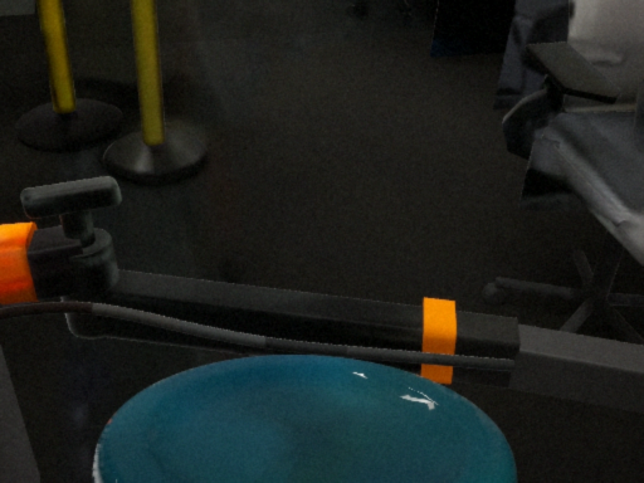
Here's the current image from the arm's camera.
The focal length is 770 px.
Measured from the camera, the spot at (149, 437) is 0.17 m away.
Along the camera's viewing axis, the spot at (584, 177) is 1.57 m out.
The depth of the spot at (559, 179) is 1.59 m.
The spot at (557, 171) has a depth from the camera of 1.59 m.
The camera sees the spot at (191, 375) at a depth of 0.20 m.
